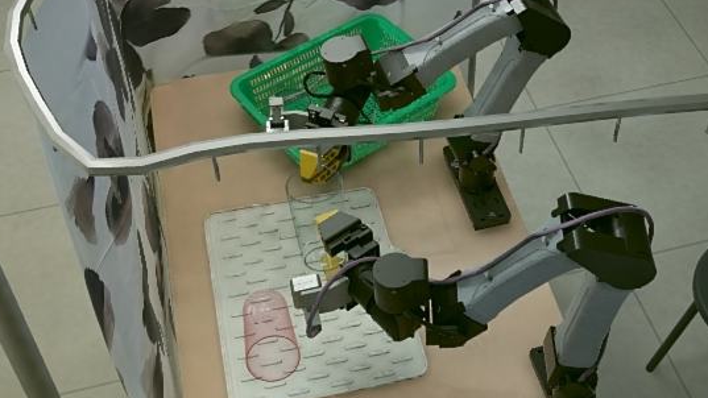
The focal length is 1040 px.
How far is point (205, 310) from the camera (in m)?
1.70
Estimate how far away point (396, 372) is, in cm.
162.4
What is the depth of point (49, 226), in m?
2.76
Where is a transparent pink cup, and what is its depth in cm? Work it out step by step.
Position in the image: (274, 332)
Edges: (243, 337), (295, 334)
Apparent size = √((295 - 243)² + (337 - 334)²) = 52 px
Real size ≈ 7.7 cm
Distance = focal length × real size / apparent size = 1040 × 7.7 / 52 = 154.0 cm
